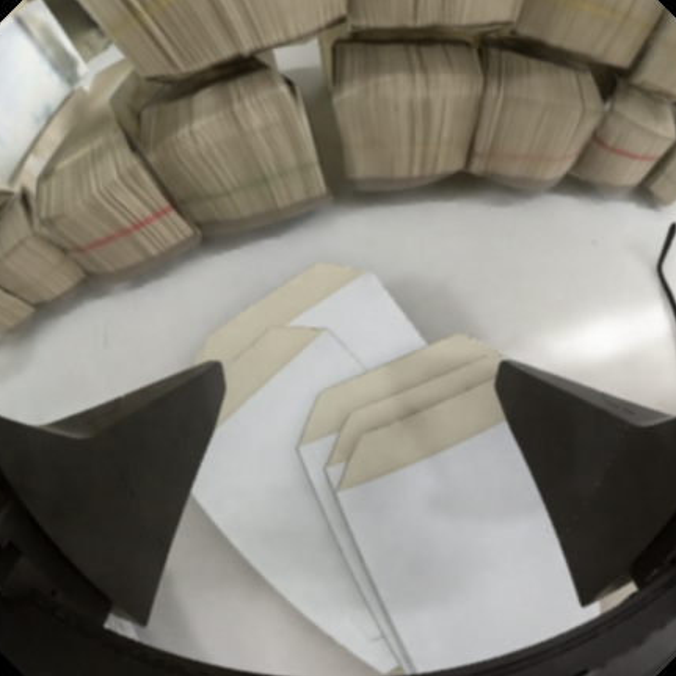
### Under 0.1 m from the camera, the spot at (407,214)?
No

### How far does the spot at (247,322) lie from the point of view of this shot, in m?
Depth: 0.149 m.

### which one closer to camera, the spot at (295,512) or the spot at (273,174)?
The spot at (295,512), by the look of it.

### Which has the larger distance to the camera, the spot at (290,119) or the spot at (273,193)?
Looks like the spot at (273,193).

